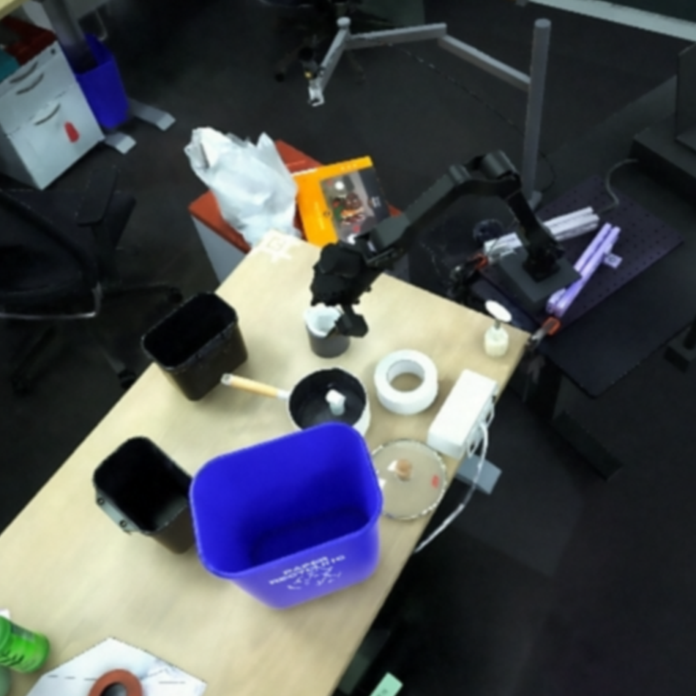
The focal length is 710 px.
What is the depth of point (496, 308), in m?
1.487
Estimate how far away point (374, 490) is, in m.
1.120
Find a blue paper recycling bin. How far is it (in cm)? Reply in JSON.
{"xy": [251, 515], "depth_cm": 131.7}
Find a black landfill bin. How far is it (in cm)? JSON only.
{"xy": [139, 485], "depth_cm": 142.9}
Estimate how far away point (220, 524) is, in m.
1.215
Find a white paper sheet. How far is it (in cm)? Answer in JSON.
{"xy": [79, 676], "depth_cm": 126.0}
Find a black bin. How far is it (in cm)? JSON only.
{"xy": [185, 340], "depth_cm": 157.5}
